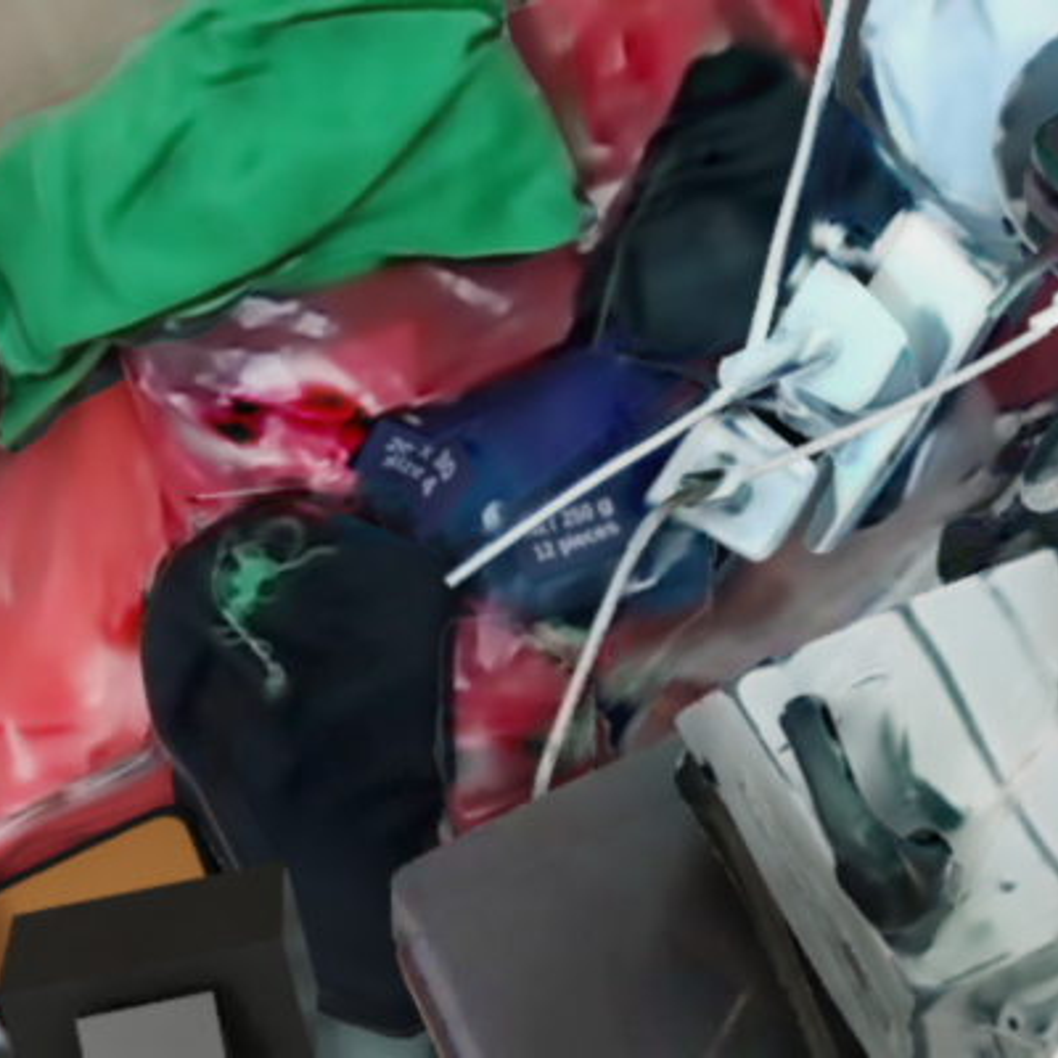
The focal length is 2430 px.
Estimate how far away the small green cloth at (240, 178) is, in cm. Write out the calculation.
Actual size ≈ 8.3 cm
Edges: (178, 11), (279, 282)
Apparent size = √((279 - 178)² + (282 - 11)²) = 289 px
Depth = focal length × actual size / apparent size = 2430 × 8.3 / 289 = 69.8 cm
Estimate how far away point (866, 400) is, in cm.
71.4
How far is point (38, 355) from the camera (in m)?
0.70
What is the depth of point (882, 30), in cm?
76.3
